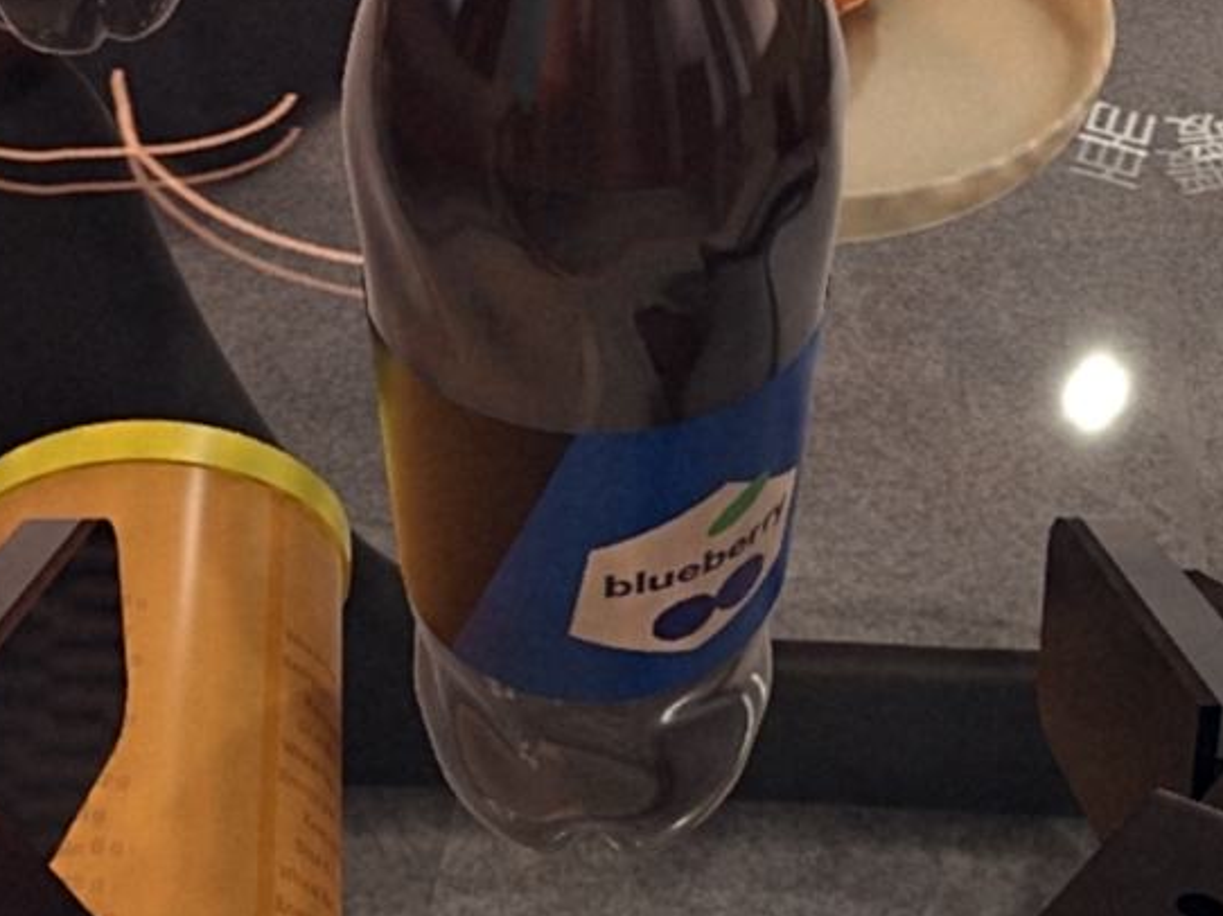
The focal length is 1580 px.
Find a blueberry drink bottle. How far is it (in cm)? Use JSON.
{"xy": [542, 150], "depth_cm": 17.0}
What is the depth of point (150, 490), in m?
0.262
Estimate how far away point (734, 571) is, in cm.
22.8
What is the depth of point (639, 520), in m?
0.208
